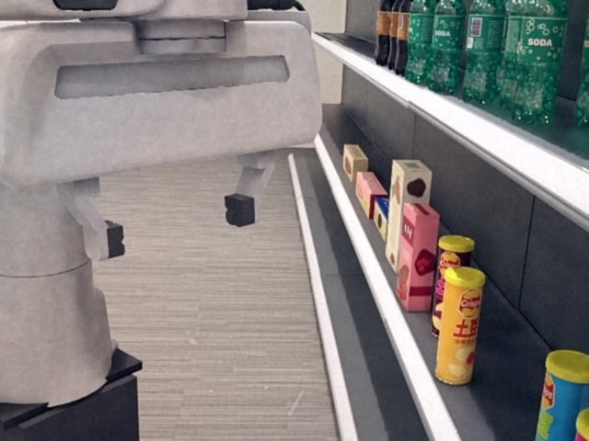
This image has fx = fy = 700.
Checking: how far is the green soda bottle seen at (480, 65) from my camera right now?
1.3 metres.
How far is the spot at (263, 400) away from the pink biscuit box seen at (419, 278)?
0.9 metres.
The pink biscuit box seen at (419, 278) — depth?
1.6 metres.
From the camera's point of view, is the spot at (31, 221) more than 1 metre away? True or false?
False.
